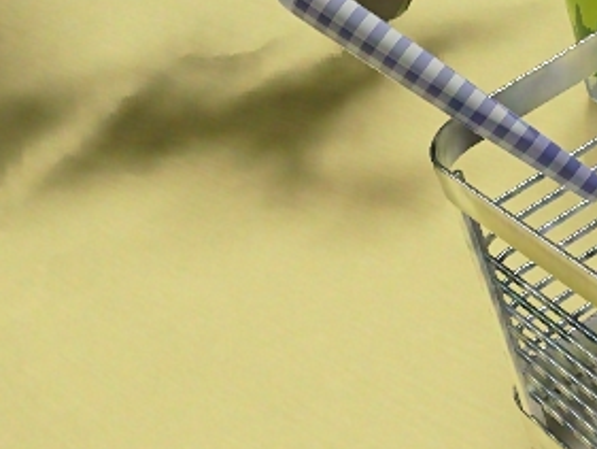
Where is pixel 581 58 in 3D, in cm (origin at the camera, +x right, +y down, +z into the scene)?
(7.1, -4.1, 35.6)

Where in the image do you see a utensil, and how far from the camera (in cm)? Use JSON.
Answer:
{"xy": [326, 20], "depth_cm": 33.4}

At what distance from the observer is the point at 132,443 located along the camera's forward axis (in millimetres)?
457

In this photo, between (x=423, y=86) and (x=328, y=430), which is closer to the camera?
(x=423, y=86)

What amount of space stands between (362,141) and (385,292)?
9.7cm

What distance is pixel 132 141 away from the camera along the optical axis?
0.62 metres

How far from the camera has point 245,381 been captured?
0.46 meters

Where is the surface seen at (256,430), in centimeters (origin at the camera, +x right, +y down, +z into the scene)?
(-1.3, 6.3, 44.2)

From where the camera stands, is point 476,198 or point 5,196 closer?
point 476,198

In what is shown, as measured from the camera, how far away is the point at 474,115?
1.096 feet

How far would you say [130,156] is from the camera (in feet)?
2.00

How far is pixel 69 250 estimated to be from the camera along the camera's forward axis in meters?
0.56

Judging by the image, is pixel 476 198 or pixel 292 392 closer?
pixel 476 198

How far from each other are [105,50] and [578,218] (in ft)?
1.01

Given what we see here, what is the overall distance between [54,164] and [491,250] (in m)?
0.23

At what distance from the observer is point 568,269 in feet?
0.96

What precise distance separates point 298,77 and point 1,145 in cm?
14.5

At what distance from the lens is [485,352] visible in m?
0.43
